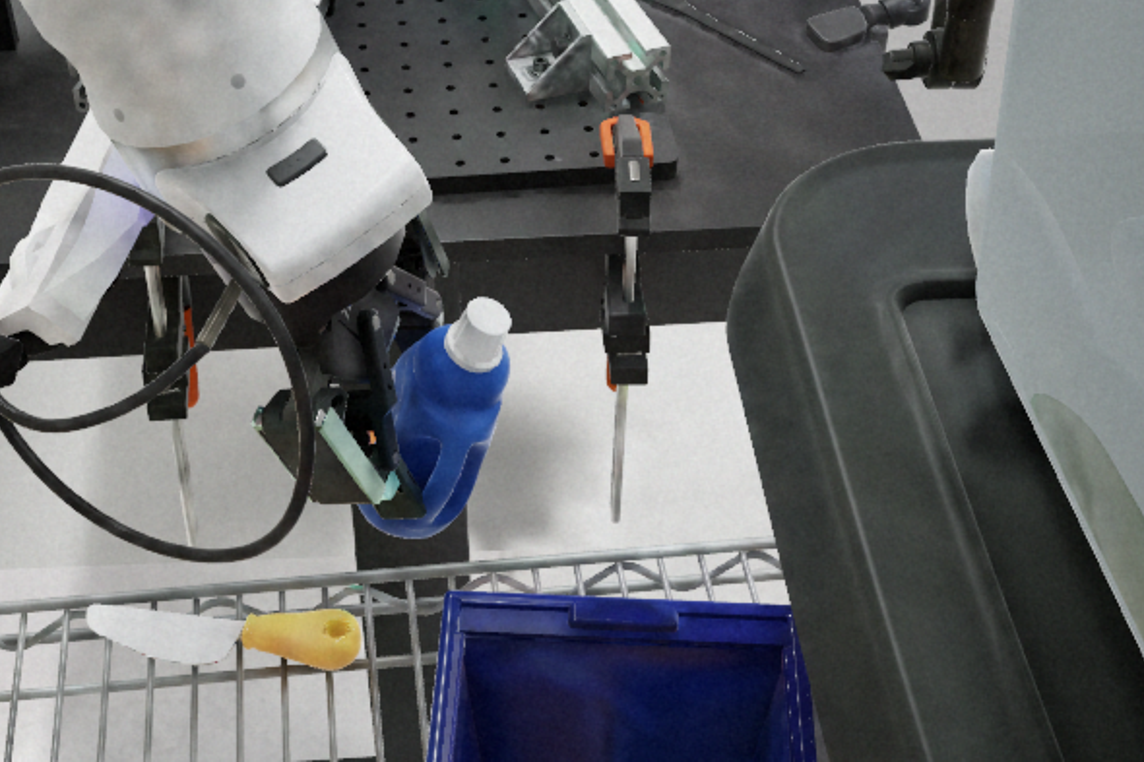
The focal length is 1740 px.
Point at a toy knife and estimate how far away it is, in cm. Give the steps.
Location: (171, 636)
Opposite edges: (99, 635), (362, 640)
Span in the image = √((362 - 99)² + (640 - 635)²) = 263 px
Actual span ≈ 12.3 cm
Depth = focal length · actual span / span in the image = 1740 · 12.3 / 263 = 81.4 cm
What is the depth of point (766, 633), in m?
0.63
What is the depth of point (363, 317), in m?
0.69
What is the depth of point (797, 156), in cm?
100.5
